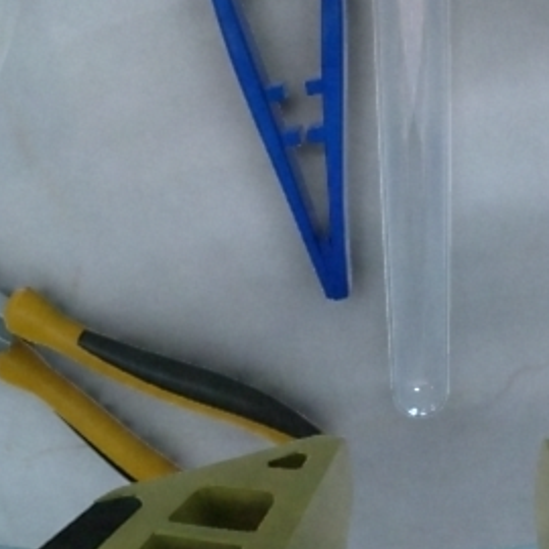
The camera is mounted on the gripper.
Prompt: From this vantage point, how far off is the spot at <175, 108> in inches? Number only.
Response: 5.0

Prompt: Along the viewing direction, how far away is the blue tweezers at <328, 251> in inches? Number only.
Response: 4.9

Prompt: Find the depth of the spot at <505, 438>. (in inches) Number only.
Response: 5.8

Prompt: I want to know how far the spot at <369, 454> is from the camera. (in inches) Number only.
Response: 6.3

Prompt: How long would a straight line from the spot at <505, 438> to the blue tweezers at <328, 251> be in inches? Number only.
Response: 2.8

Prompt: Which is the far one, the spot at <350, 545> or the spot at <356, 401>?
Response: spot at <350, 545>

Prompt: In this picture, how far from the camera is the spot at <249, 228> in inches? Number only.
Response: 5.3

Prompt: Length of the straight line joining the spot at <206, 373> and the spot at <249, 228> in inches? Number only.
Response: 1.4

